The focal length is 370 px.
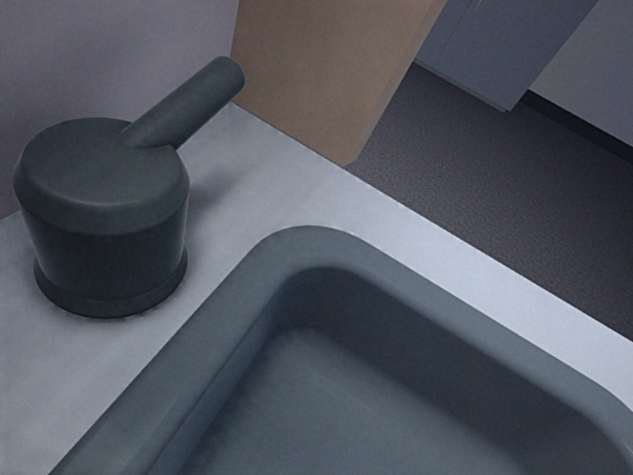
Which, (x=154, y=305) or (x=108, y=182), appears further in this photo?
(x=154, y=305)

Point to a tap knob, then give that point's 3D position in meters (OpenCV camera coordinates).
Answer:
(98, 233), at (-0.047, -0.001, 0.080)

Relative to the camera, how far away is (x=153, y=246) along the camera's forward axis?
92 mm

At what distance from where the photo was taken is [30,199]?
0.255 ft

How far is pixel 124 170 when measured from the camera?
0.278ft

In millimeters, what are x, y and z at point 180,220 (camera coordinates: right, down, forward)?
(-36, -4, 97)

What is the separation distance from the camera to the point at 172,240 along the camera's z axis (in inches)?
3.87

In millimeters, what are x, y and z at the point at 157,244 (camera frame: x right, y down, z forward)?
(-40, 2, 93)

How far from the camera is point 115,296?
0.326 feet

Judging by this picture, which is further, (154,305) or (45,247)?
(154,305)

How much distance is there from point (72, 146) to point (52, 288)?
4.0 cm

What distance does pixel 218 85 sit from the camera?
0.349 ft

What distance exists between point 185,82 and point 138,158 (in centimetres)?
2.9

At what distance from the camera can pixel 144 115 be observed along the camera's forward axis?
0.313 ft

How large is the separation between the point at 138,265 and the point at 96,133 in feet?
0.11

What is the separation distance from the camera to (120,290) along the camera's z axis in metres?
0.10

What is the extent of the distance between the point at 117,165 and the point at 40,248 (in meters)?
0.03
